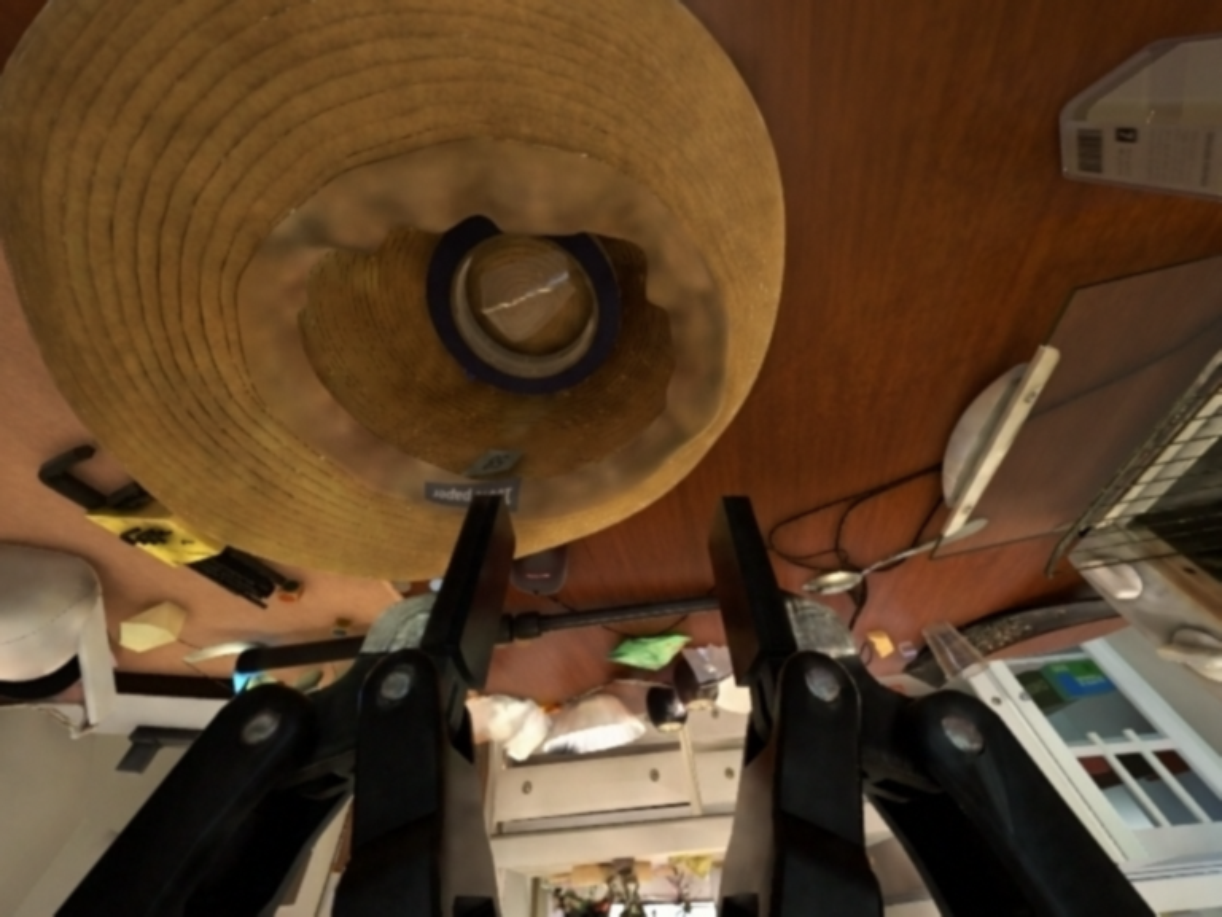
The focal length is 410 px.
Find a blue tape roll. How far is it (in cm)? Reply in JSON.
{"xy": [513, 378], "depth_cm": 25.9}
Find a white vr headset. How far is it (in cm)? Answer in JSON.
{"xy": [62, 612], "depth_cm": 35.4}
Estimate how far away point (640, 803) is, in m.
1.373
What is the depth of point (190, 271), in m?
0.145
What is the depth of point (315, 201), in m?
0.139
